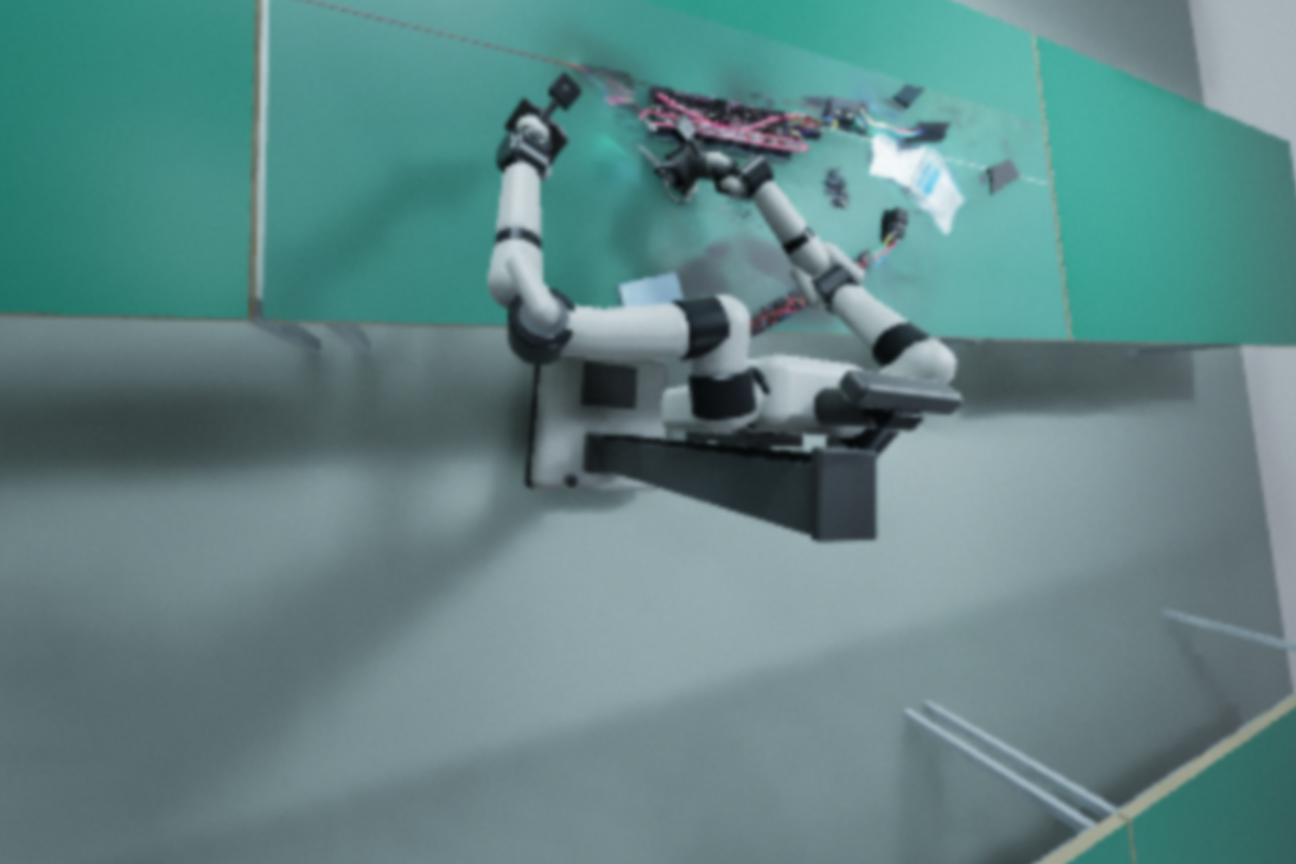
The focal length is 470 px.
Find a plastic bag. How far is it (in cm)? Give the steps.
Pixel: (929, 173)
Edges: (919, 163), (951, 227)
Size in the image = sqrt((951 - 919)**2 + (227 - 163)**2) = 72 px
Real size ~ 23.0 cm
Depth = focal length * real size / size in the image = 470 * 23.0 / 72 = 150.1 cm
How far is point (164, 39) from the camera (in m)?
0.80
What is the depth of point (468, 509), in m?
1.61
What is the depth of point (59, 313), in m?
0.72
